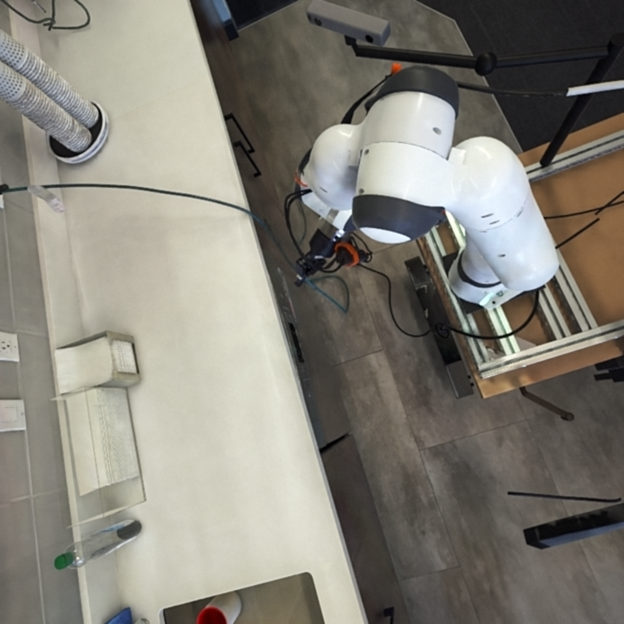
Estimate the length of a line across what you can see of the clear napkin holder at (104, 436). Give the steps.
Physical size ≈ 31.5 cm
Edges: (83, 386), (105, 517)
Size in pixels = √((105 − 83)² + (517 − 386)²) = 133 px
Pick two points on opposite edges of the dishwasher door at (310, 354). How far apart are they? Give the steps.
Physical size ≈ 58.6 cm
Edges: (288, 277), (335, 439)
Size in pixels = √((335 − 288)² + (439 − 277)²) = 169 px
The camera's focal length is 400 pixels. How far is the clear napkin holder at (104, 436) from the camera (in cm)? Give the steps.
Distance from the camera = focal length × physical size / size in pixels = 400 × 31.5 / 133 = 94.7 cm
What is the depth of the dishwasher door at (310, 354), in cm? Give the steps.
Distance from the camera = focal length × physical size / size in pixels = 400 × 58.6 / 169 = 138.7 cm
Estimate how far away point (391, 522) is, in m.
1.699
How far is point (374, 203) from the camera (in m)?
0.492
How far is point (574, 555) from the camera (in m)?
1.535
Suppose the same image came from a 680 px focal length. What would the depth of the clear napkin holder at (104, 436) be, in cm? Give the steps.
Distance from the camera = focal length × physical size / size in pixels = 680 × 31.5 / 133 = 161.1 cm
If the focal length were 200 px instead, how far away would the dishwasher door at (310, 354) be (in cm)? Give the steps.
Distance from the camera = focal length × physical size / size in pixels = 200 × 58.6 / 169 = 69.3 cm
